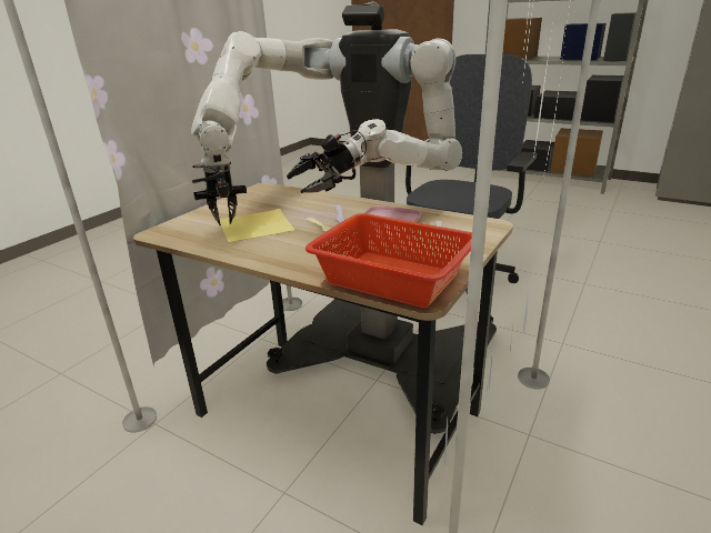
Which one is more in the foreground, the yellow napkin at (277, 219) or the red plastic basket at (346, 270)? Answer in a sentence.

Of the yellow napkin at (277, 219) and the red plastic basket at (346, 270), nearest the camera position is the red plastic basket.

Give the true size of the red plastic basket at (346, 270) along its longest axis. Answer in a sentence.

The longest measurement of the red plastic basket at (346, 270) is around 35 cm.

